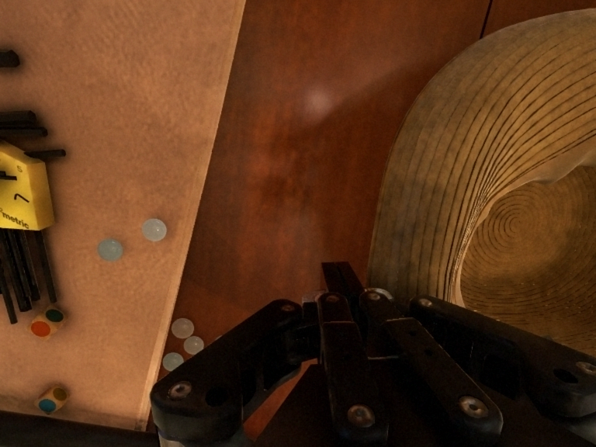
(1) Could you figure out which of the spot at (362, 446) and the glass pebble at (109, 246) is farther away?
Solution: glass pebble at (109, 246)
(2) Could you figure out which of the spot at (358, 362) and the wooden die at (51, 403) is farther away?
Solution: wooden die at (51, 403)
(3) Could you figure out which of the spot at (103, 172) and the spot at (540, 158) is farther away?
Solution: spot at (103, 172)
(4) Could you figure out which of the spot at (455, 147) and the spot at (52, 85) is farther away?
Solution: spot at (52, 85)
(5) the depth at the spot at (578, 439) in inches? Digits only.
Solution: 2.8
